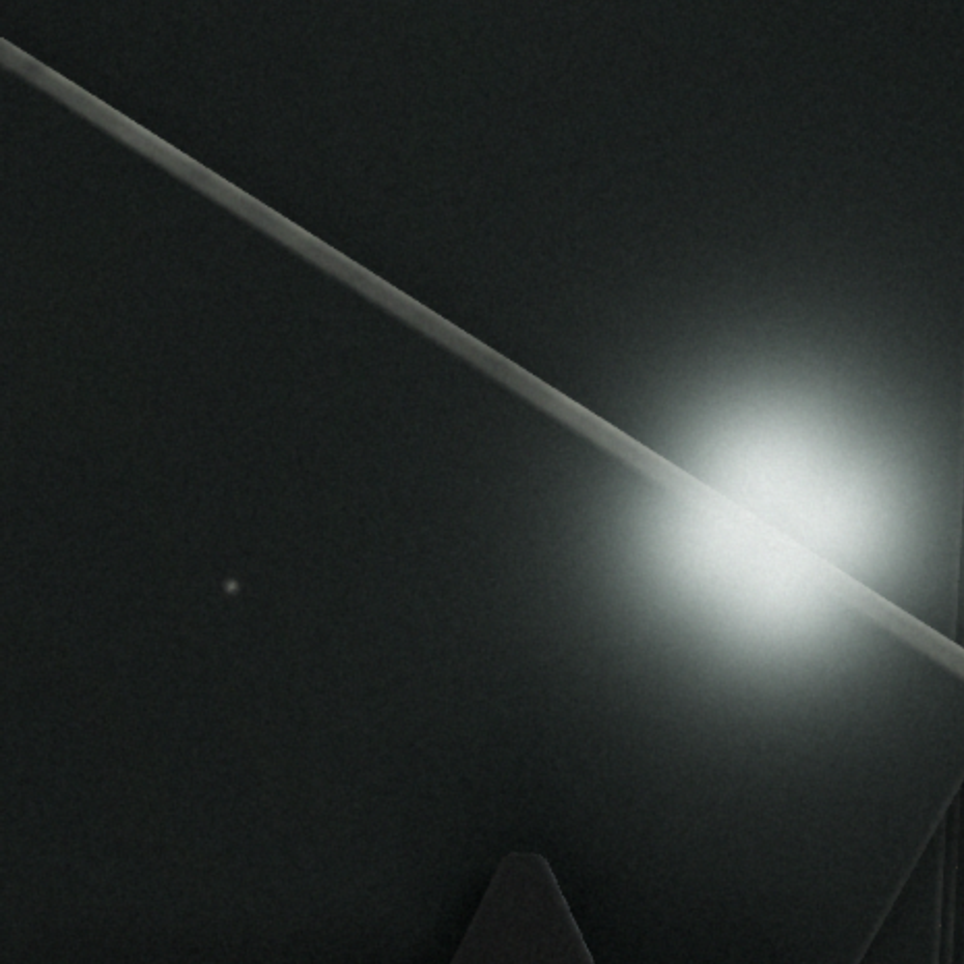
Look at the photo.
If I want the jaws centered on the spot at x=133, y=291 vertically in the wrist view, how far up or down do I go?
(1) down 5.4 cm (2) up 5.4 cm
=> (2)
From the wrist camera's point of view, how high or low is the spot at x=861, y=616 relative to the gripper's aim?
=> Up 1.8 cm.
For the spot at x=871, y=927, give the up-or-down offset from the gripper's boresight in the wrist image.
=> Down 1.2 cm.
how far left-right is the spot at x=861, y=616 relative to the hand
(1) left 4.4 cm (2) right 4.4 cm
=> (2)
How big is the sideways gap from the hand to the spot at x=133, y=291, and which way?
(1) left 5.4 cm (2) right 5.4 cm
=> (1)
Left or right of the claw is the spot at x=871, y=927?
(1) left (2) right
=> (2)
